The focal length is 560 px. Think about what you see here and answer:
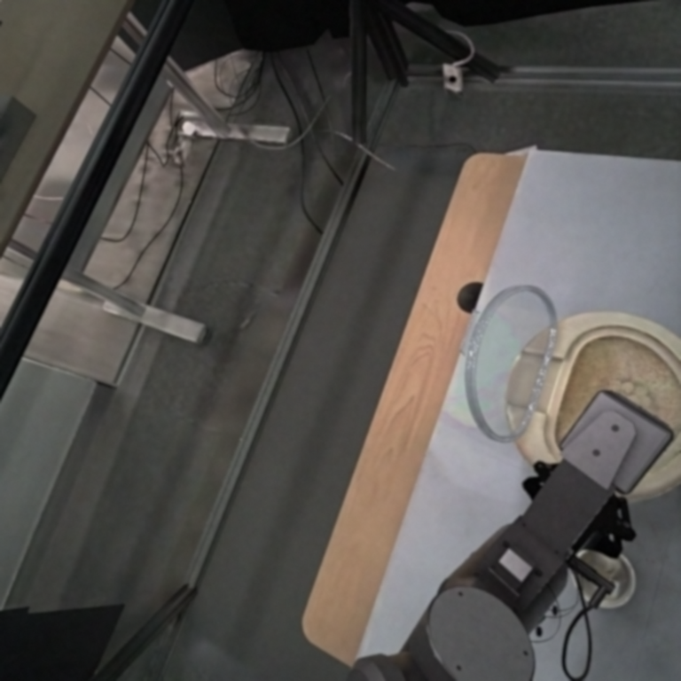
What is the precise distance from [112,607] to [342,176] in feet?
4.609

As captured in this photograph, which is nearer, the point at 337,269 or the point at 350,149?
the point at 337,269

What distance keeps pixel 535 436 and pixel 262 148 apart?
5.555 feet

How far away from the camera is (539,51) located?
5.598 ft

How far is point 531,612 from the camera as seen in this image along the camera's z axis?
1.132 feet

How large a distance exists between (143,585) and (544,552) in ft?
5.176

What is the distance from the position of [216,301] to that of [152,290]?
28.6 cm

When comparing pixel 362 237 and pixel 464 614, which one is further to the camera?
pixel 362 237

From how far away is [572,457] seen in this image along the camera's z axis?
13.22 inches

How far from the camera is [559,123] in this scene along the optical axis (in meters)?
1.606

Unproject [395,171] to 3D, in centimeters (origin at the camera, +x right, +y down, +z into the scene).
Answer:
(17.1, -53.1, 176.6)

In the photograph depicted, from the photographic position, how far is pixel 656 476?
21.35 inches

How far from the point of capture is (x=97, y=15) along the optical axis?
54.23 inches

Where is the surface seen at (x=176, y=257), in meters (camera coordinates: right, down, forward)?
(-0.586, -0.295, 2.001)

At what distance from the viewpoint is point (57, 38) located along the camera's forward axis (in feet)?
4.657

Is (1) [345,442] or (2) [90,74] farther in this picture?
(1) [345,442]

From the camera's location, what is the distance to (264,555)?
5.009 ft
